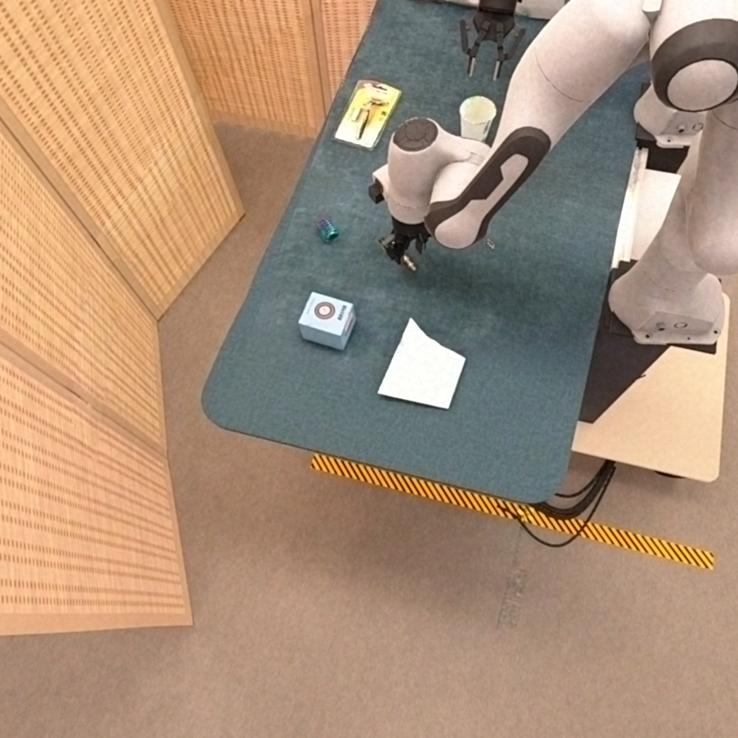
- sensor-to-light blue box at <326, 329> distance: 1.19 m
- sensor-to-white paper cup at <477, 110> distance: 1.40 m
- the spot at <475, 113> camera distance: 1.41 m
